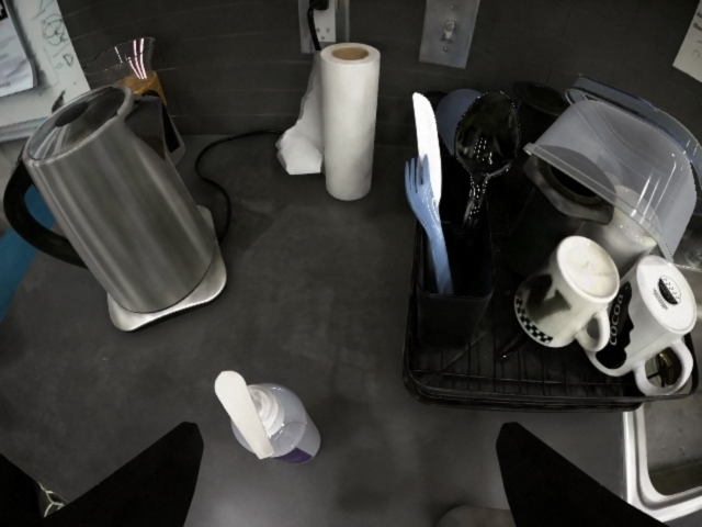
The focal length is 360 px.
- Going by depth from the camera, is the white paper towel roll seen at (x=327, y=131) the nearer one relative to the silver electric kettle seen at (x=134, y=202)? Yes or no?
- No
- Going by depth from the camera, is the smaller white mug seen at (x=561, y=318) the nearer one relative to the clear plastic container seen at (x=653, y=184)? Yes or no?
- No
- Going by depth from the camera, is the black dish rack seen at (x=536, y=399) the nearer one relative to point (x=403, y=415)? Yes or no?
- Yes
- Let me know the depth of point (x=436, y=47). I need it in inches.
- 16.0 in
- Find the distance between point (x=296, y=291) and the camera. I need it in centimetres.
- 41.2 cm
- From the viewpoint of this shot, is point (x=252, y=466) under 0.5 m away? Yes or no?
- Yes
